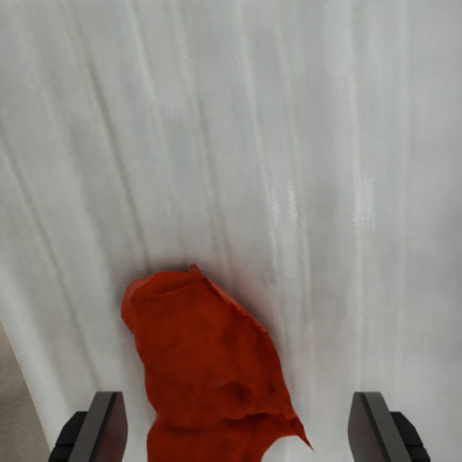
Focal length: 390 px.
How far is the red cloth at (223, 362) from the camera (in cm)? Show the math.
True span ≈ 4.3 cm
Endpoints: (144, 377), (277, 353)
Span in the image = √((277 − 144)² + (377 − 353)²) = 135 px
Distance from the camera = focal length × true span / span in the image = 390 × 4.3 / 135 = 12.4 cm
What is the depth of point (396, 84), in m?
0.11
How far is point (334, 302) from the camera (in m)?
0.14
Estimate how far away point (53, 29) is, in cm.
10.4
